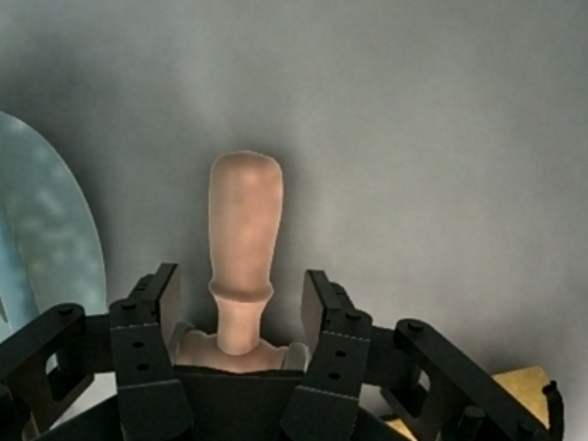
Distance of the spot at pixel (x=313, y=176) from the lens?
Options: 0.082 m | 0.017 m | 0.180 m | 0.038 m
0.180 m
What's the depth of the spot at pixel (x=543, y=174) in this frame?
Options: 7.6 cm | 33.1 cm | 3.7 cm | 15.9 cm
15.9 cm
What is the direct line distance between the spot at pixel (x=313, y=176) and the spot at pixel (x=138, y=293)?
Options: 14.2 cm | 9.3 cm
9.3 cm
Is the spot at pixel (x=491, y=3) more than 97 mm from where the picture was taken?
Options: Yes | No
Yes
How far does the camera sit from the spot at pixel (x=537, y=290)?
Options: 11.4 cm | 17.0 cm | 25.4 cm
17.0 cm
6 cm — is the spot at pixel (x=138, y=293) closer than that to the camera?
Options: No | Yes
No
